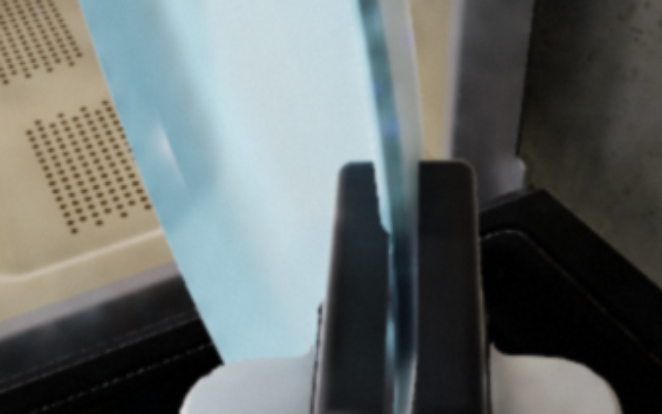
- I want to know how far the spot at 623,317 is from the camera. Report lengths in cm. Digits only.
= 36
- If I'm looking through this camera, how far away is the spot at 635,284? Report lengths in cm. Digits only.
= 37
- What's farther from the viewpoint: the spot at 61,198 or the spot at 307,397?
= spot at 61,198
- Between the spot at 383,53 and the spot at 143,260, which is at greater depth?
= spot at 143,260
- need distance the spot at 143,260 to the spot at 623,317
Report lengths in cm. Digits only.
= 17
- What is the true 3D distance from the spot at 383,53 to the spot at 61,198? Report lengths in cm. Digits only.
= 35
